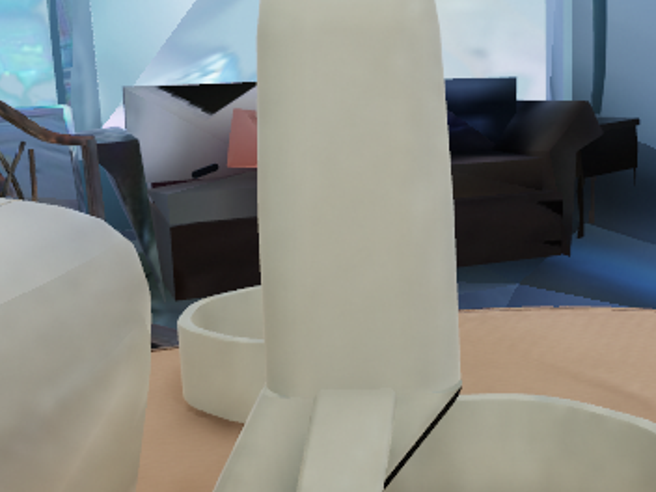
quick check: the surface at <336, 49> or the surface at <511, 438> closer to cam?
A. the surface at <511, 438> B. the surface at <336, 49>
=> B
If you stretched a string from the surface at <284, 245> straight to the surface at <336, 49>, how long would it be?
A. 0.9 cm B. 3.5 cm C. 1.4 cm D. 2.2 cm
=> B
dist the surface at <306, 243> to the surface at <13, 276>?
A. 12.3 cm B. 5.8 cm
=> B
What's the camera's distance to the surface at <13, 276>?
A. 7.6 cm B. 3.1 cm C. 11.9 cm D. 4.9 cm
=> C
Check whether the distance from the camera to the surface at <379, 319> exceeds 8 cm.
A. Yes B. No
=> A
How far does the camera sit from the surface at <349, 19>?
A. 8.1 cm B. 11.4 cm C. 16.0 cm
=> C
